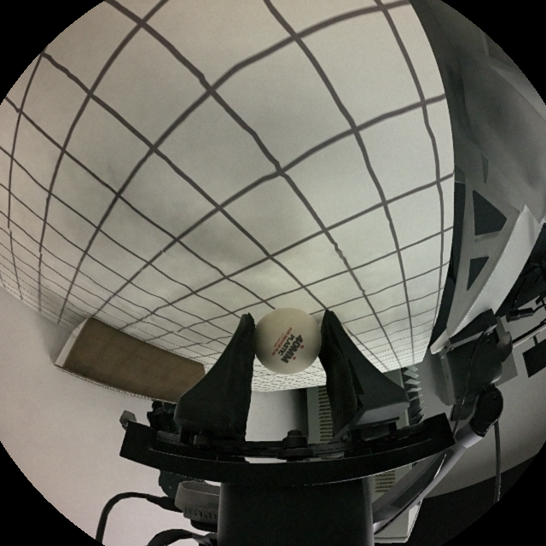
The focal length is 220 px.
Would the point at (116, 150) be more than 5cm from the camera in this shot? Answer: Yes.
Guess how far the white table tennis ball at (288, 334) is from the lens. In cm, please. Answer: About 10.7cm.
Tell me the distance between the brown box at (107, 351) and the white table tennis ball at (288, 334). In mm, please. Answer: About 281mm.
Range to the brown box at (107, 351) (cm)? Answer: About 23.3cm.
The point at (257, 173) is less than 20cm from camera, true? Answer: Yes.
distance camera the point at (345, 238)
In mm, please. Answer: About 133mm.
